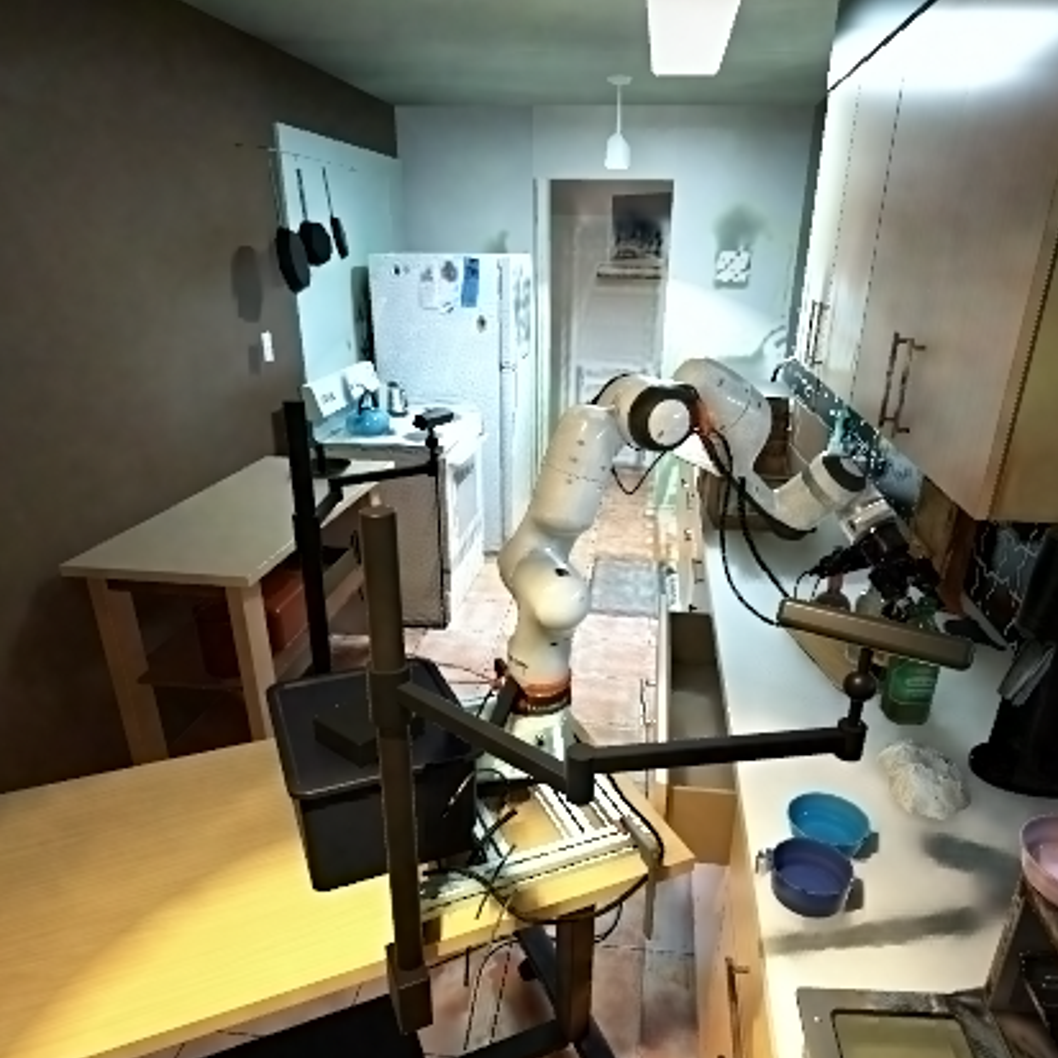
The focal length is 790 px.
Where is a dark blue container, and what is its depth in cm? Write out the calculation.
Position in the image: (823, 869)
Opposite edges: (804, 837), (804, 917)
Apparent size = 917 - 837 = 80 px
Real size ≈ 11.5 cm
Depth = focal length × real size / apparent size = 790 × 11.5 / 80 = 113.6 cm
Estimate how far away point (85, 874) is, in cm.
123.8
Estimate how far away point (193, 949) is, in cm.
111.2
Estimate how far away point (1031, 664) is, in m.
1.233
